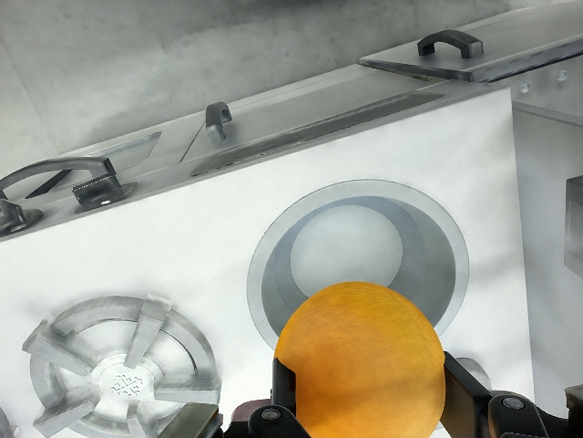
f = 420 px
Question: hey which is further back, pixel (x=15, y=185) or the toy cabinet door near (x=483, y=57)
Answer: pixel (x=15, y=185)

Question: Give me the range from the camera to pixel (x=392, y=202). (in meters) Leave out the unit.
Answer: 0.320

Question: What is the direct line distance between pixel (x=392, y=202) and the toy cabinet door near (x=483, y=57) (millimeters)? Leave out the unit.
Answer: 156

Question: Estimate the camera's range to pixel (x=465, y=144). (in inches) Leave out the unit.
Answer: 10.9

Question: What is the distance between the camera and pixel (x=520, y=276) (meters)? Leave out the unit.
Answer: 0.319

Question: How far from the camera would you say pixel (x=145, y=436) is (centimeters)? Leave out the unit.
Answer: 32.1

